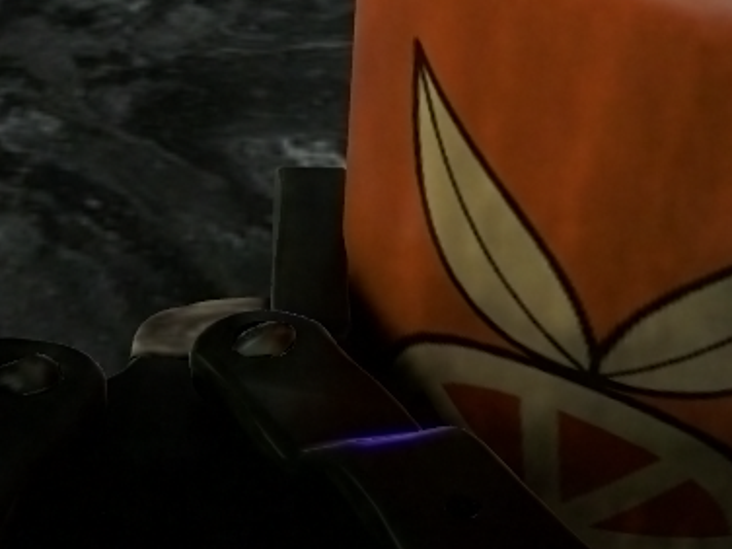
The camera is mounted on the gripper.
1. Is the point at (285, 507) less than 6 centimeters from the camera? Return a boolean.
False
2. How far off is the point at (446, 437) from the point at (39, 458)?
The estimated distance from the point at (446, 437) to the point at (39, 458) is 3.0 centimeters.
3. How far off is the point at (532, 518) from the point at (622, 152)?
The point at (622, 152) and the point at (532, 518) are 2.6 centimeters apart.
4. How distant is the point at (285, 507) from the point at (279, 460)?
The vector from the point at (279, 460) to the point at (285, 507) has a length of 0.3 centimeters.
